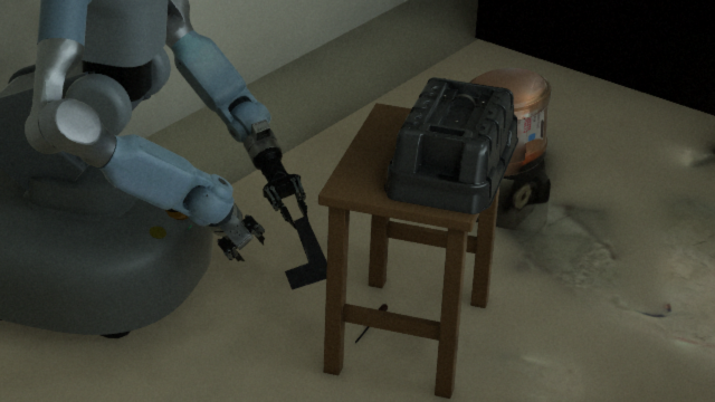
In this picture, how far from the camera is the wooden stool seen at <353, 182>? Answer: 3.15 metres
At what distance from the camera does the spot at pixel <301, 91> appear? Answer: 4.54 metres
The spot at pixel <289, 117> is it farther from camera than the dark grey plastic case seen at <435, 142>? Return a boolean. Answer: True
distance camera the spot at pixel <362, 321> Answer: 3.26 metres
